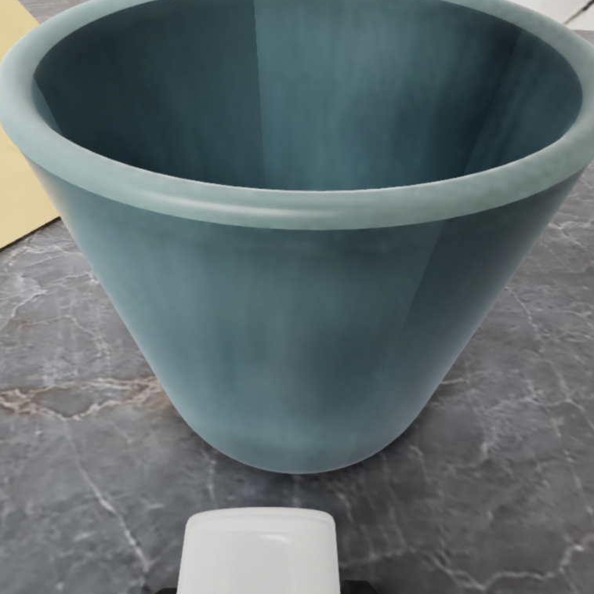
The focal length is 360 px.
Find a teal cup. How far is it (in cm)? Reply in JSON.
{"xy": [318, 307], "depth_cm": 3.4}
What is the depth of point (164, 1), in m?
0.06
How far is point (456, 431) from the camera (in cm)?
9.3
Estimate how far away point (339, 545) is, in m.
0.08
